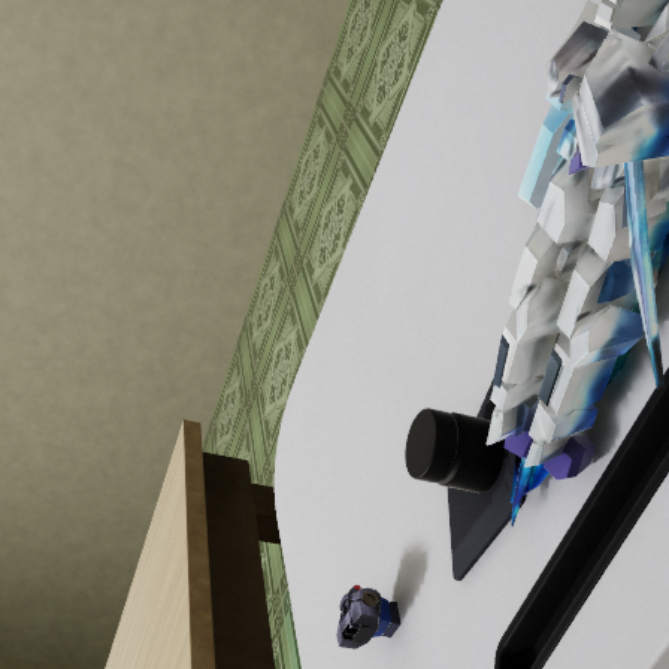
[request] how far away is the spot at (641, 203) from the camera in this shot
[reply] 254 mm
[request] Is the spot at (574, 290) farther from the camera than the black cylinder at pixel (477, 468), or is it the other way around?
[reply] the black cylinder at pixel (477, 468)
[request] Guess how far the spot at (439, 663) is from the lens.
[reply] 382 mm
